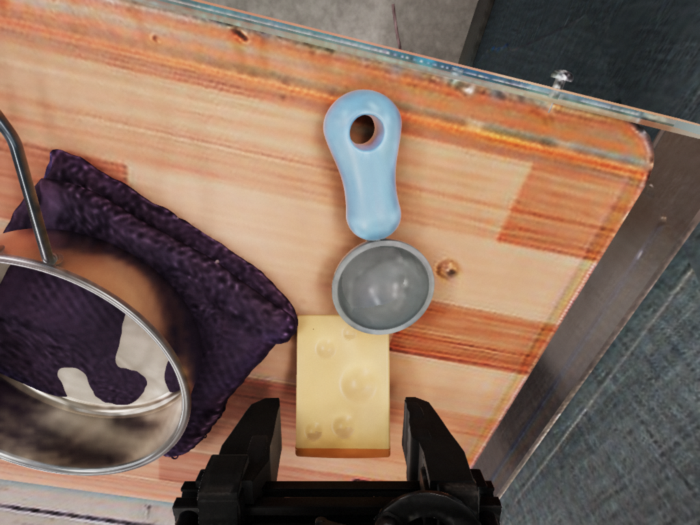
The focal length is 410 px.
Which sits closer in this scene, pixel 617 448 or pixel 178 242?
pixel 178 242

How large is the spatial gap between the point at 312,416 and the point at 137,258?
0.296ft

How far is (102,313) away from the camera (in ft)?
0.51

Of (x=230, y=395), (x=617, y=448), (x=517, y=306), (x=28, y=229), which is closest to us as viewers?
(x=28, y=229)

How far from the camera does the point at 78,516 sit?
0.735 feet

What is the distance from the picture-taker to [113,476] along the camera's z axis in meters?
0.23

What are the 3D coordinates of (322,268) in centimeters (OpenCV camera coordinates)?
(-1.1, 0.3, 16.1)

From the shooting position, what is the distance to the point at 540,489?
26.2cm

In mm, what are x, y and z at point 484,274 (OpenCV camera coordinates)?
(53, 5, 162)

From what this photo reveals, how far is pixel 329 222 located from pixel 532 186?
73 millimetres

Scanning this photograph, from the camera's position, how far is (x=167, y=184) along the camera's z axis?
145mm

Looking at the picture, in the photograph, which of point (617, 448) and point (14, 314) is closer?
point (14, 314)

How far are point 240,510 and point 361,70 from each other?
0.14 m

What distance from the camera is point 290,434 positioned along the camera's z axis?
210mm

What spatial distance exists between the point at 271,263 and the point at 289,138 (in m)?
0.05

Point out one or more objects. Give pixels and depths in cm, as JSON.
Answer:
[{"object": "scoop spoon", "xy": [385, 272], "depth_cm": 15.8}, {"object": "cheese block", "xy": [346, 357], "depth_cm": 16.8}, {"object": "silver metal pan", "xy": [167, 323], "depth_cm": 13.7}]

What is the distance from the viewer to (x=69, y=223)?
139 millimetres

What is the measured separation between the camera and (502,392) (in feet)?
0.64
